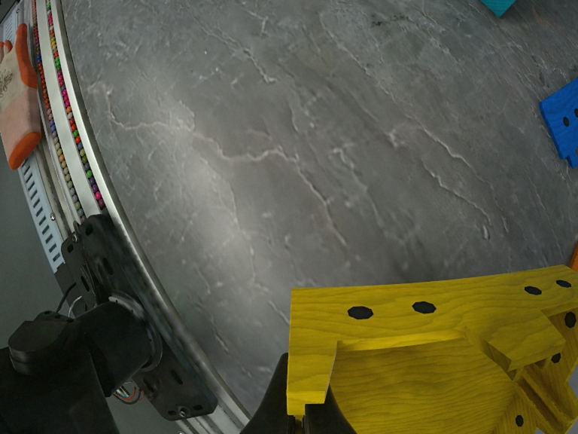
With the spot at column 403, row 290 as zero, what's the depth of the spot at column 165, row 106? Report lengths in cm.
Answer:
9.9 cm
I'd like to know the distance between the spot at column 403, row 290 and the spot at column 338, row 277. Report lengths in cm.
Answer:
9.5 cm
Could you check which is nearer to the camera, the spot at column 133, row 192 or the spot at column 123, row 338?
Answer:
the spot at column 123, row 338
